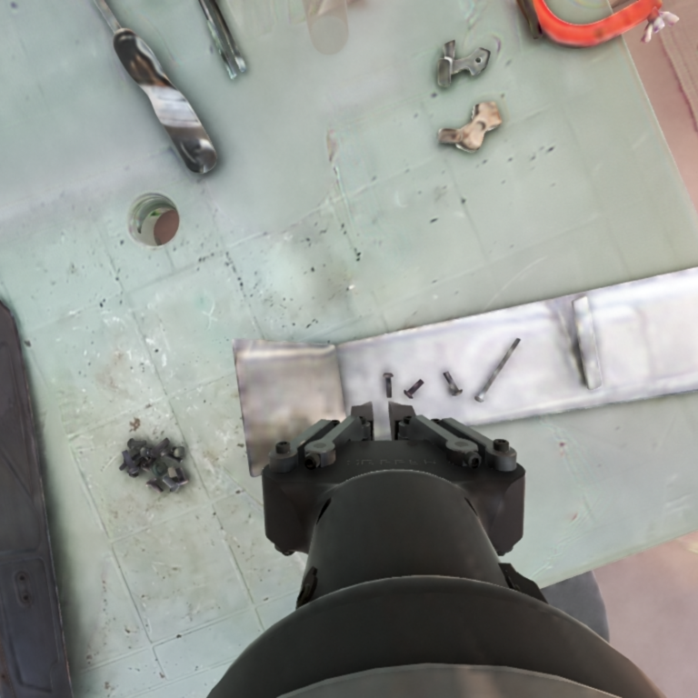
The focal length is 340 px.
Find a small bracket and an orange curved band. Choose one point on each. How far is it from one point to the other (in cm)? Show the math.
Small bracket: at (465, 138), depth ≈ 26.7 cm
Orange curved band: at (613, 23), depth ≈ 25.7 cm
Difference in the image plane ≈ 13.6 cm
Depth difference = 26.7 - 25.7 = 1.0 cm
Distance = sqrt(difference in the image plane^2 + depth difference^2) = sqrt(13.6^2 + 1.0^2) = 13.6 cm
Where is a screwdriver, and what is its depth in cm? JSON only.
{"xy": [181, 121], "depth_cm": 25.8}
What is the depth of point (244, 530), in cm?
28.5
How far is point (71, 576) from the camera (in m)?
0.291
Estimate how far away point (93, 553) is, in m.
0.290
